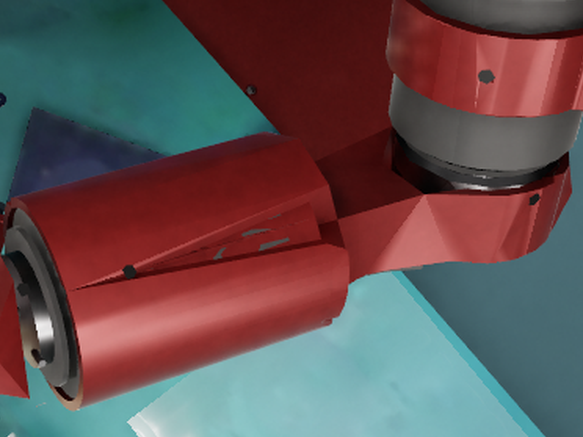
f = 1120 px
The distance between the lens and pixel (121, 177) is 35.3 cm.
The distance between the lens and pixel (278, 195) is 35.7 cm.
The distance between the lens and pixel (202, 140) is 74.9 cm.
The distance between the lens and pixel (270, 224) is 35.6 cm.
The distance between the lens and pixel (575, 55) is 36.4 cm.
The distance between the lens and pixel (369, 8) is 123.9 cm.
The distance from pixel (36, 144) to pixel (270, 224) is 39.4 cm.
